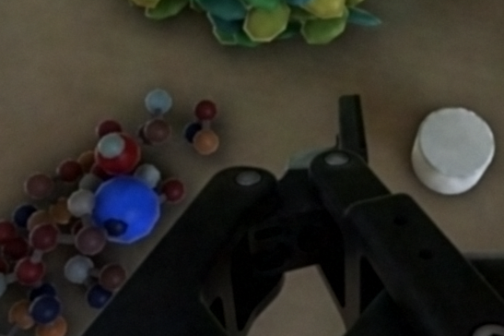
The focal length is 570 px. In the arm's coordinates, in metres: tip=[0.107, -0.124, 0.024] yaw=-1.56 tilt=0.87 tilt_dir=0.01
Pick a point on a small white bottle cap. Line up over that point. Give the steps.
Small white bottle cap: at (442, 154)
Spot straight below the gripper: (431, 150)
Error right in the picture ≈ 0.004 m
Error up in the picture ≈ -0.002 m
Picture right, in the arm's axes = (cos(yaw), sin(yaw)) = (cos(-1.56), sin(-1.56)) = (0.011, -1.000)
Picture up, in the arm's axes = (-sin(yaw), cos(yaw)) = (1.000, 0.011)
Move = error right × picture right + error up × picture up = 0.004 × (0.011, -1.000) + (-0.002) × (1.000, 0.011) = (-0.002, -0.004) m
Goal = tip + move = (0.107, -0.124) + (-0.002, -0.004) = (0.105, -0.128) m
Length of the move = √((-0.002)² + (-0.004)²) = 0.004 m
Lined up to begin with (within 0.02 m)? 0.004 < 0.02, so yes
